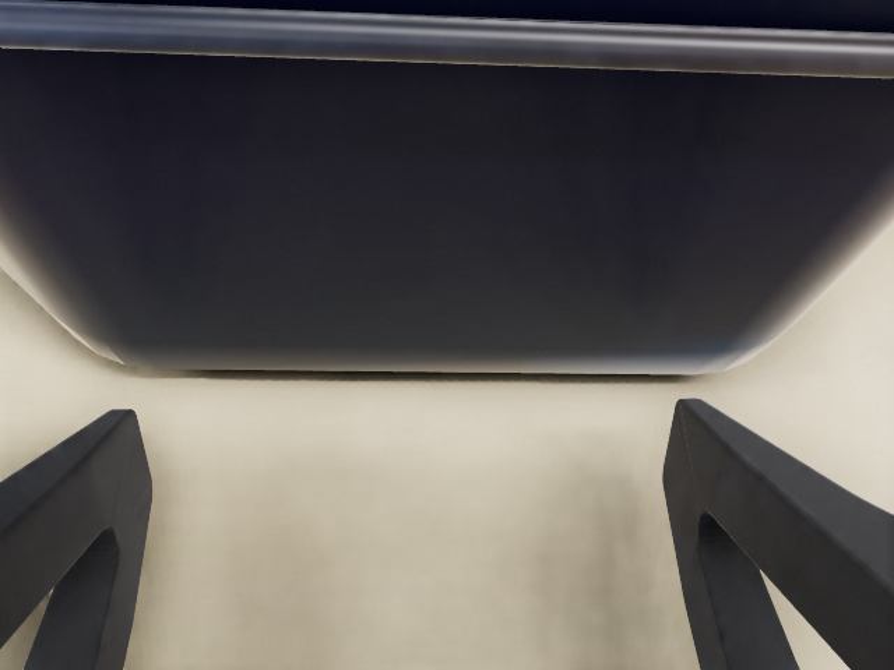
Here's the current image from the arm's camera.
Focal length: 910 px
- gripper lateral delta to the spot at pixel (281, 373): 1.9cm left.
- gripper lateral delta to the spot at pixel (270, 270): 1.6cm left.
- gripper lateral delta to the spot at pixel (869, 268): 7.6cm right.
